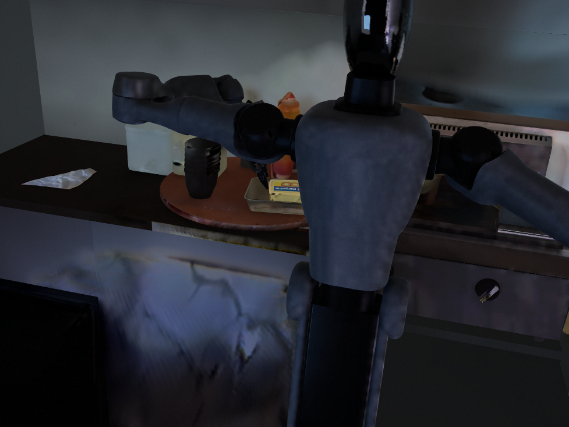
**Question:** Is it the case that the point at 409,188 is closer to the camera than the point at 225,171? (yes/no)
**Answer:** Yes.

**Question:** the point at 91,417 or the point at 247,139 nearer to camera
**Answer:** The point at 247,139.

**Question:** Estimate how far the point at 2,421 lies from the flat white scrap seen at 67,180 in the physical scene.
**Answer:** Approximately 3.0 feet.

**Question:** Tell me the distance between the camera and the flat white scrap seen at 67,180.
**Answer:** Approximately 6.5 feet.

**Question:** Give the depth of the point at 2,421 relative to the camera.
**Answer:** Approximately 7.0 feet.

